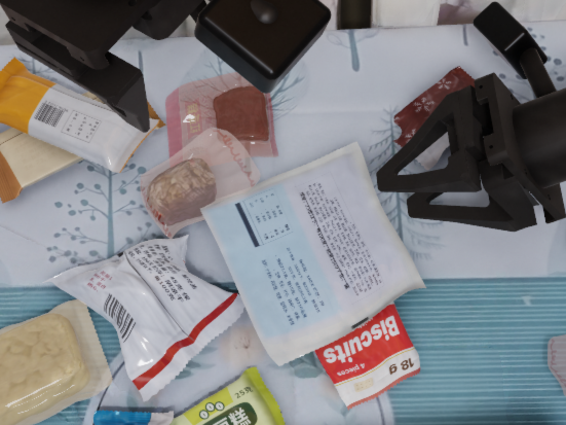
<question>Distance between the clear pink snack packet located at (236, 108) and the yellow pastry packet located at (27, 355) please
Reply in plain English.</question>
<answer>roughly 0.247 m</answer>
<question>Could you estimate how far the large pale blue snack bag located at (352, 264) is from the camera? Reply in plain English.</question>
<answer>0.849 m, roughly.</answer>
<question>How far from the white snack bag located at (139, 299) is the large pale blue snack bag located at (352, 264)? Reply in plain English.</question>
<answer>About 0.149 m.</answer>
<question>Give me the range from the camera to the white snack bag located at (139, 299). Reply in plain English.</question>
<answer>I'd say 0.819 m.</answer>
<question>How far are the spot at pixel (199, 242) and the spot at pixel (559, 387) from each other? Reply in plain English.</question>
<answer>roughly 0.277 m</answer>
